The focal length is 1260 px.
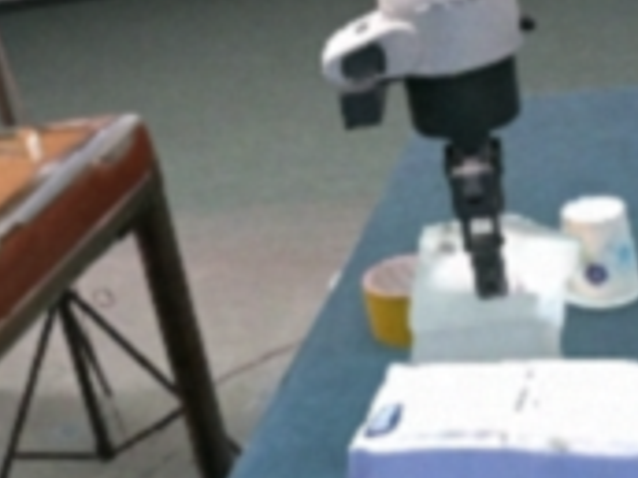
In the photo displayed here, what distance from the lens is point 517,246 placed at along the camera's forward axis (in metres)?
0.92

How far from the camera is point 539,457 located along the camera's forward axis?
799 millimetres

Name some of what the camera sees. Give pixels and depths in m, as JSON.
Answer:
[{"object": "white tissue pack", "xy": [535, 453], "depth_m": 0.800}]

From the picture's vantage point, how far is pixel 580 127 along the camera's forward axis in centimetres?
161.3

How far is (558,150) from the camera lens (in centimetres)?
155.5

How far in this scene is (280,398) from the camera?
111.0cm

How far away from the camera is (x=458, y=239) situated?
90.9 centimetres

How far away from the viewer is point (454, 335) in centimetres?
94.3

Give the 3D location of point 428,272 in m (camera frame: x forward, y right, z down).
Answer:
(0.910, 0.077, 0.024)

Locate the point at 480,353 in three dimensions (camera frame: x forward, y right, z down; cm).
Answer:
(94.5, 11.8, 8.5)

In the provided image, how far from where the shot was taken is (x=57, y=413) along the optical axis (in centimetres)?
273.3
